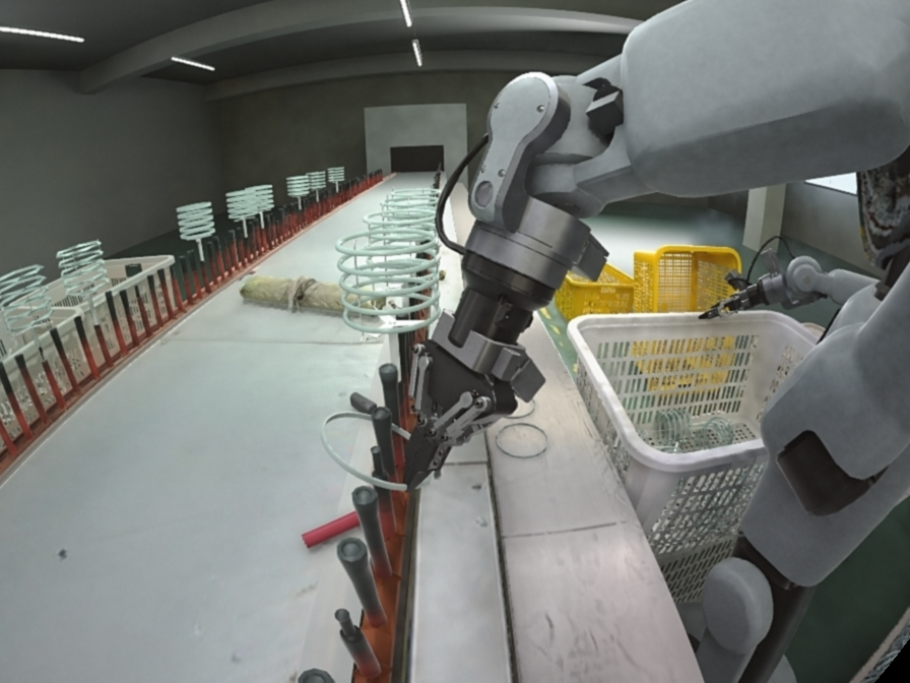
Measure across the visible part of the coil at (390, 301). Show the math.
True span: about 10.3 cm
Edges: (341, 303), (438, 301)
Apparent span = sqrt((438 - 341)^2 + (303 - 301)^2) = 97 px
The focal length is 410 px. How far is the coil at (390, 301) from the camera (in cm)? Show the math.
Distance = focal length * true span / apparent span = 410 * 10.3 / 97 = 43.5 cm
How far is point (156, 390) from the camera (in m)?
0.635
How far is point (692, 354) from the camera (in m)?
1.056
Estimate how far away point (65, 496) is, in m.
0.357
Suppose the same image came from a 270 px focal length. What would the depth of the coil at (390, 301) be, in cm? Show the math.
Distance = focal length * true span / apparent span = 270 * 10.3 / 97 = 28.7 cm
